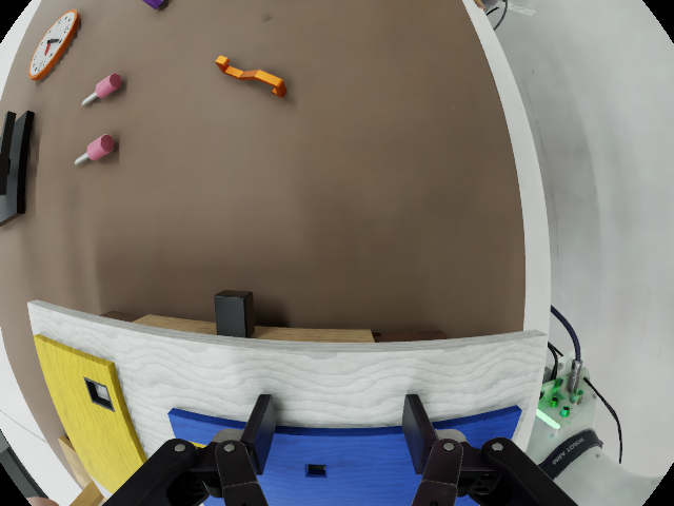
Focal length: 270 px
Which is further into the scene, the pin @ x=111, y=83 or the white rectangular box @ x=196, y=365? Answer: The pin
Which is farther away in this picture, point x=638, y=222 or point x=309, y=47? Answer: Point x=638, y=222
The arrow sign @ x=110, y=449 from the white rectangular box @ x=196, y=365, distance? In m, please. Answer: Approx. 0.137 meters
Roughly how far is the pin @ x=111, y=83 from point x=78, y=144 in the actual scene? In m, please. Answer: Approx. 0.082 meters
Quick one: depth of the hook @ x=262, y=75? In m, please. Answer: Approx. 0.167 meters
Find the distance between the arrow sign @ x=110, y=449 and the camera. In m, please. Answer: Approx. 0.117 meters
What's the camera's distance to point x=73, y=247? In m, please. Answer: Approx. 0.197 meters
